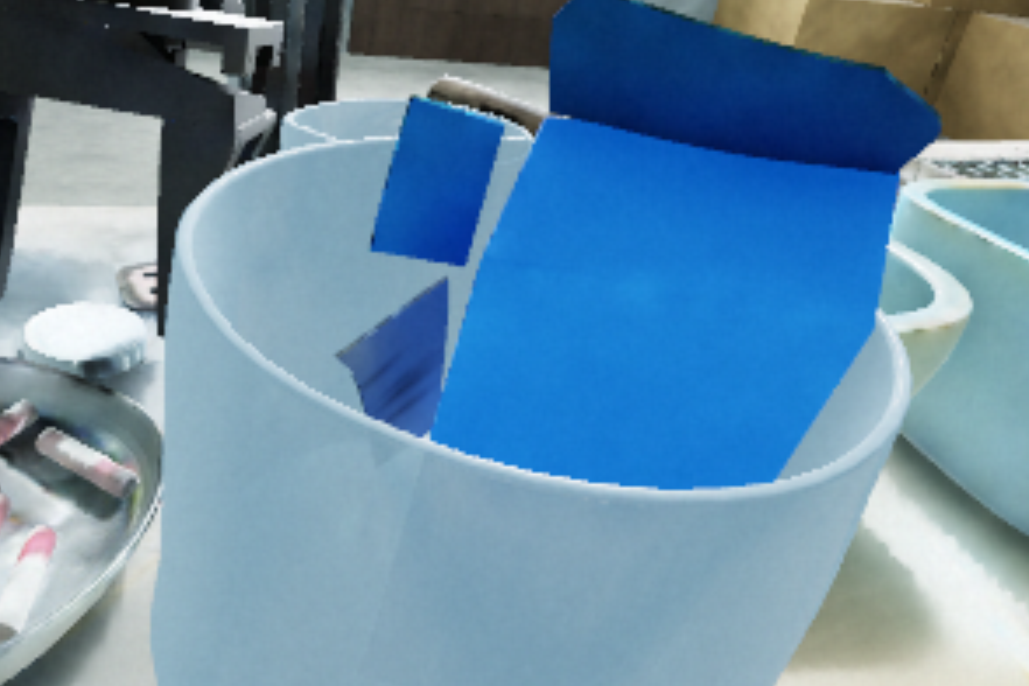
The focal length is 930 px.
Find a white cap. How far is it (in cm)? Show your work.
Pixel: (106, 351)
Edges: (25, 341), (146, 341)
Size in the image = 146 - 25 = 121 px
Physical size: about 3.7 cm
Depth = focal length * physical size / size in the image = 930 * 3.7 / 121 = 28.4 cm
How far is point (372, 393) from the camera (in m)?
0.179
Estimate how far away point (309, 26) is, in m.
0.915
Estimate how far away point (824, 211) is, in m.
0.140
